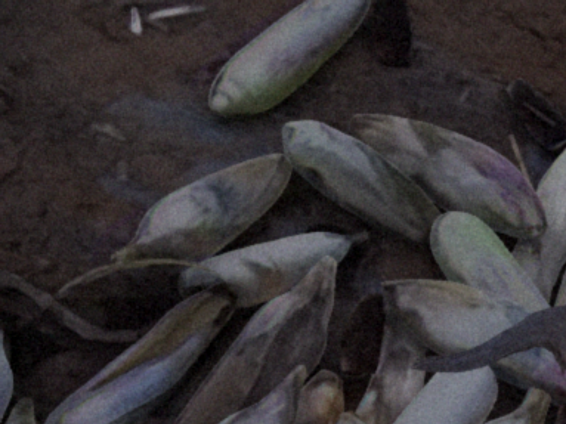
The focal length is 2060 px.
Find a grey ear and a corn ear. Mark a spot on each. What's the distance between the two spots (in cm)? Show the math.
Grey ear: pixel (355, 175), depth ≈ 178.0 cm
Corn ear: pixel (169, 343), depth ≈ 163.0 cm
Gap in the image plane ≈ 19.8 cm
Depth gap = 178.0 - 163.0 = 15.0 cm
Straight-line distance = sqrt(gap in the image plane^2 + depth gap^2) = sqrt(19.8^2 + 15.0^2) = 24.8 cm
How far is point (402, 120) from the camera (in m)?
1.842
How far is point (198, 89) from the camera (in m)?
1.931
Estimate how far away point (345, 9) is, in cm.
195.1
